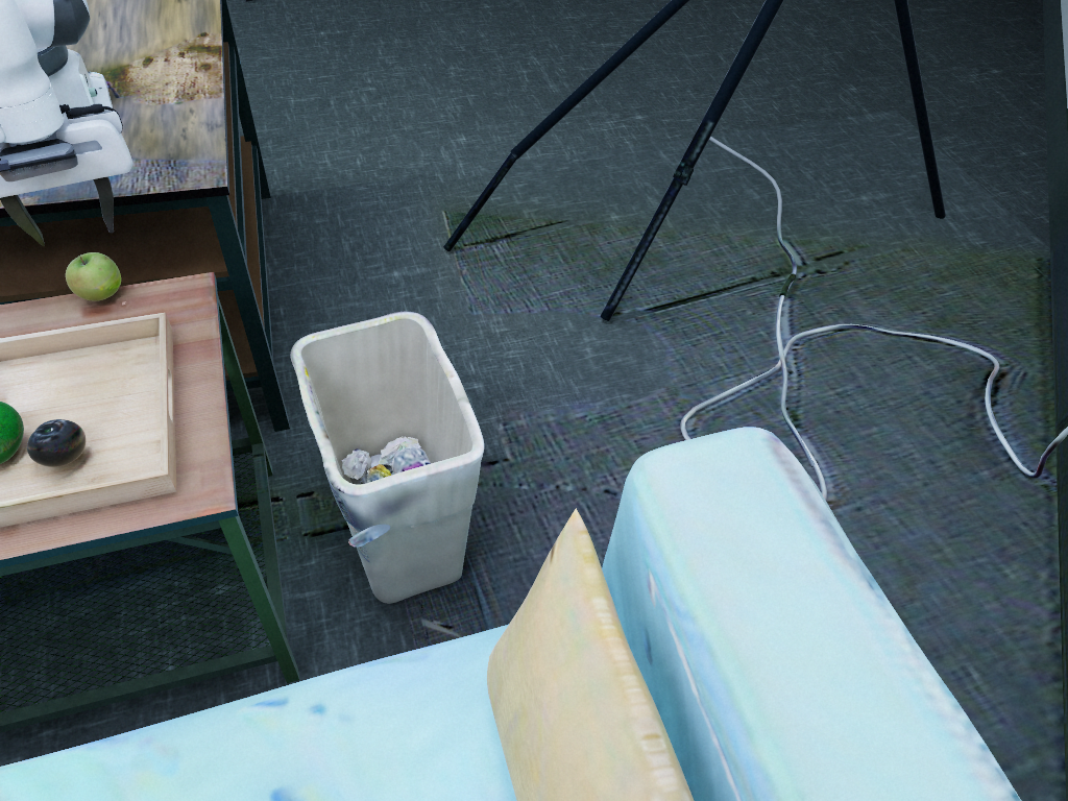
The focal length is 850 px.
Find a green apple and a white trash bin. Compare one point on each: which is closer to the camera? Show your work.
Green apple: pixel (82, 275), depth ≈ 118.5 cm
White trash bin: pixel (392, 371), depth ≈ 143.5 cm
Comparison: 118.5 < 143.5
Answer: green apple
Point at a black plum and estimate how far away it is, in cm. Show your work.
Location: (64, 451)
Edges: (56, 419), (56, 466)
Size in pixels = 466 - 419 = 47 px
Real size ≈ 5.6 cm
Depth = focal length · real size / size in pixels = 850 · 5.6 / 47 = 101.3 cm
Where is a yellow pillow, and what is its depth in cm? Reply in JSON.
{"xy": [589, 744], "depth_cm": 64.9}
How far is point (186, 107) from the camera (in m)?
1.415
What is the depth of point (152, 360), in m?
1.156
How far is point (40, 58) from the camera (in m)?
1.225
